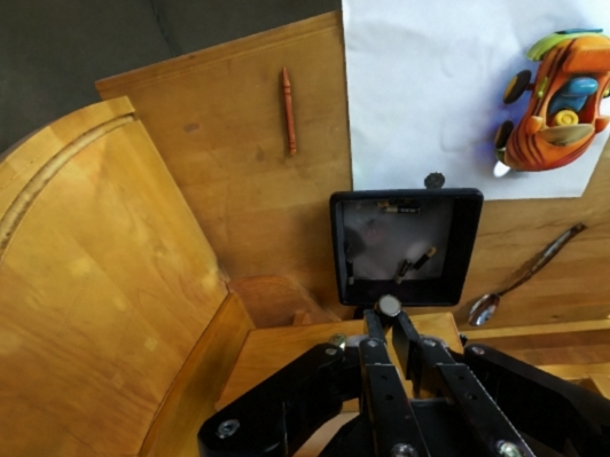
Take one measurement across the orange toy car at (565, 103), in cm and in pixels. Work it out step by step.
Physical size ≈ 9.3 cm
Edge pixels: (514, 76), (607, 125)
Apparent size = √((607 - 514)² + (125 - 76)²) = 105 px
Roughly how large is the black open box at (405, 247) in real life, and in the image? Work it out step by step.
Physical size ≈ 17.1 cm
Edge pixels: (332, 247), (473, 247)
Apparent size = 473 - 332 = 141 px
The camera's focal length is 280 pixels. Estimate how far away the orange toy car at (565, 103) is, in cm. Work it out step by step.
Distance from the camera = focal length × physical size / apparent size = 280 × 9.3 / 105 = 24.8 cm
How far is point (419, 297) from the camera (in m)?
0.409
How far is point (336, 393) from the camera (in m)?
0.114
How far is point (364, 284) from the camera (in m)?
0.434
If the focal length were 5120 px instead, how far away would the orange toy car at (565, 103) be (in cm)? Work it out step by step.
Distance from the camera = focal length × physical size / apparent size = 5120 × 9.3 / 105 = 453.5 cm
